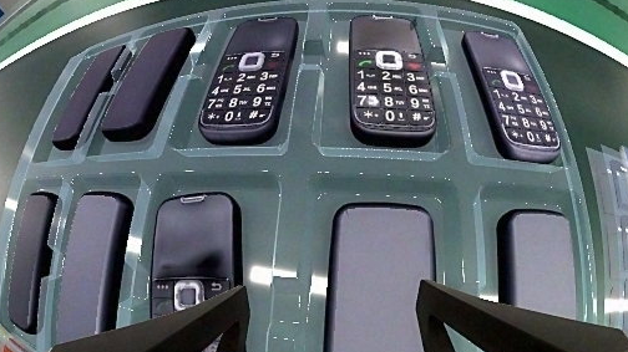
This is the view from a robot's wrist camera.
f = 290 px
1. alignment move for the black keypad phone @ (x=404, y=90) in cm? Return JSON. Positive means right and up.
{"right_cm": 4.6, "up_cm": 8.3}
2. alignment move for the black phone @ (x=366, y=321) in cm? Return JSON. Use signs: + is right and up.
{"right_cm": 1.6, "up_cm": -2.1}
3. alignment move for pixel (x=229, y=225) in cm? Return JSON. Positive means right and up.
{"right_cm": -5.2, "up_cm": 1.2}
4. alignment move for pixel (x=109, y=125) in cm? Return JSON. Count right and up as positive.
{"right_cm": -16.9, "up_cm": 7.2}
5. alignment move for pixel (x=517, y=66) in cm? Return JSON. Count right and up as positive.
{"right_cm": 14.5, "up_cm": 11.6}
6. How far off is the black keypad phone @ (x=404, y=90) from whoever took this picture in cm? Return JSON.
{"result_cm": 16.4}
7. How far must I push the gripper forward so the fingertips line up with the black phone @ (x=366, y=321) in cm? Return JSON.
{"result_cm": 1.1}
